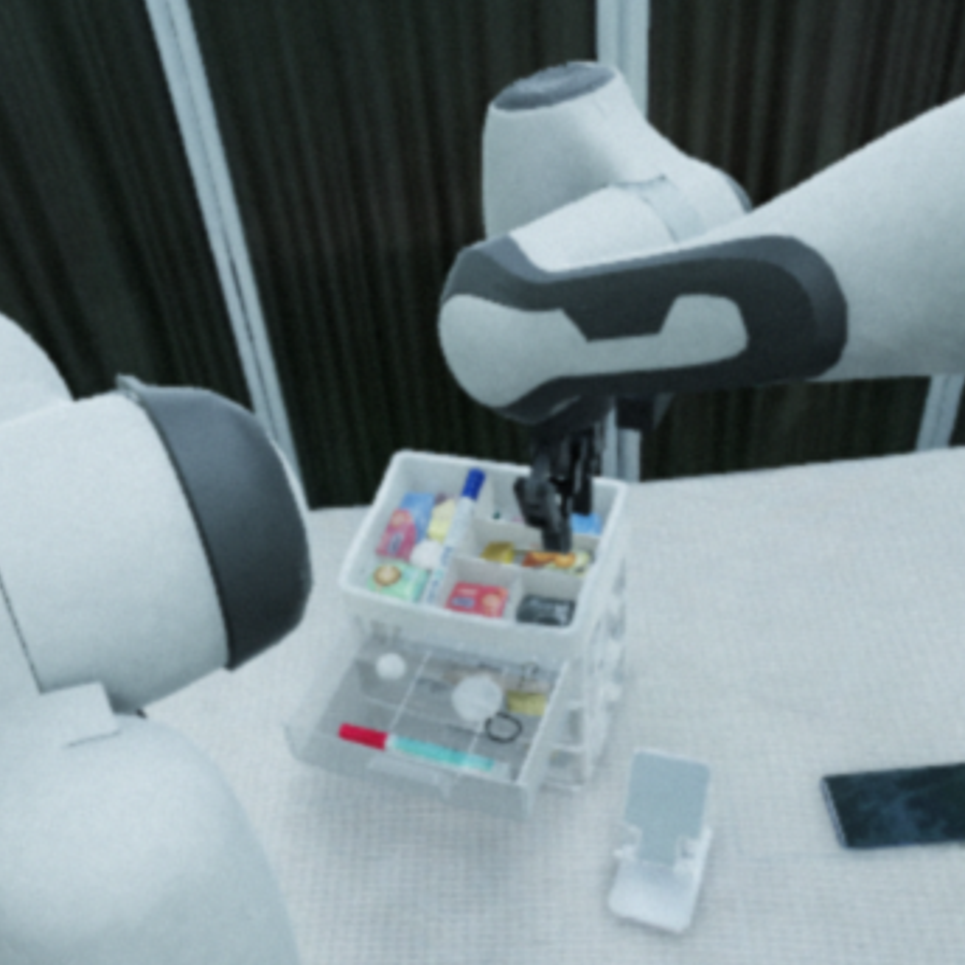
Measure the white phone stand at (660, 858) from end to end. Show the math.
Physical span ≈ 14.6 cm
Opposite edges: (650, 925), (676, 755)
Span in pixels = √((676 - 650)² + (925 - 755)²) = 172 px
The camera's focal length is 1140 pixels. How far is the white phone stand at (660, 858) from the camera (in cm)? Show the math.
Distance from the camera = focal length × physical span / span in pixels = 1140 × 14.6 / 172 = 96.8 cm
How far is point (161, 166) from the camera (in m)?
1.35
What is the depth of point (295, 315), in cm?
153.8
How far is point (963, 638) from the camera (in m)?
1.08
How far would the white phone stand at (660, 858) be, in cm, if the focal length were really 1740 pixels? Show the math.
Distance from the camera = focal length × physical span / span in pixels = 1740 × 14.6 / 172 = 147.7 cm
